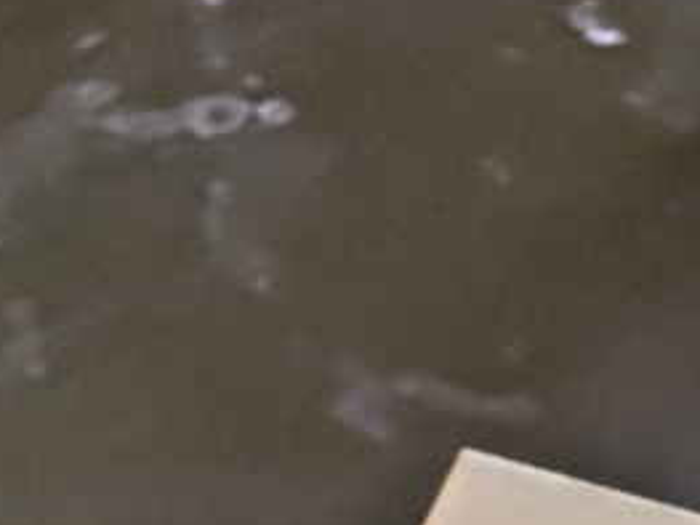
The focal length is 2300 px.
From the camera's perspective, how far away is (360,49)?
1.144 ft

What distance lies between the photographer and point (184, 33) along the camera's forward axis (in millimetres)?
356

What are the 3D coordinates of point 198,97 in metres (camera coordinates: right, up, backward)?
(-0.022, 0.025, -0.346)

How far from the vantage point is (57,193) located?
0.335 m

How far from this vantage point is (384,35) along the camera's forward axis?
1.149 ft

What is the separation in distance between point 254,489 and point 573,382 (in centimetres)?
4.4

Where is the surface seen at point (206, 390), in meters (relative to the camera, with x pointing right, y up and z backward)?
(-0.019, -0.017, -0.306)

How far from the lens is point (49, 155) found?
34.1 cm

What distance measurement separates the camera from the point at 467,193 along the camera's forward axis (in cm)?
32.6

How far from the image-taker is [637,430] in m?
0.293

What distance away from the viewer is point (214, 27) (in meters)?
0.356

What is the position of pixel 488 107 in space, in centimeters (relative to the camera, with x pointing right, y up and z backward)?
(2.0, 2.3, -33.7)

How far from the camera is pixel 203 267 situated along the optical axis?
1.055ft
